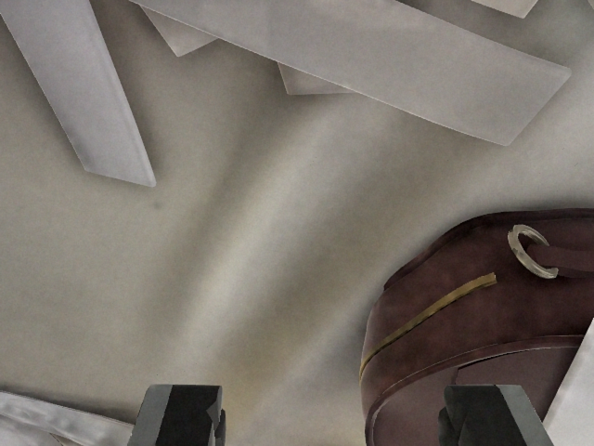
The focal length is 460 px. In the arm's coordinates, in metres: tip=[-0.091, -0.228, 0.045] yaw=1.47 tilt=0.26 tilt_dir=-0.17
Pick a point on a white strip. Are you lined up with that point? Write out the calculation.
White strip: at (63, 48)
Where the gripper would land: (321, 126)
Gap right in the picture ≈ -0.083 m
Gap up in the picture ≈ 0.037 m
Picture right, in the arm's axes = (cos(yaw), sin(yaw)) = (cos(1.47), sin(1.47)) = (0.101, 0.995)
Picture up, in the arm's axes = (-sin(yaw), cos(yaw)) = (-0.995, 0.101)
Move = gap right * picture right + gap up * picture up = -0.083 * (0.101, 0.995) + 0.037 * (-0.995, 0.101) = (-0.045, -0.079) m
Goal = tip + move = (-0.091, -0.228) + (-0.045, -0.079) = (-0.136, -0.307) m
Length of the move = sqrt((-0.045)^2 + (-0.079)^2) = 0.091 m
Lined up (within 0.02 m)? 0.091 >= 0.02, so no
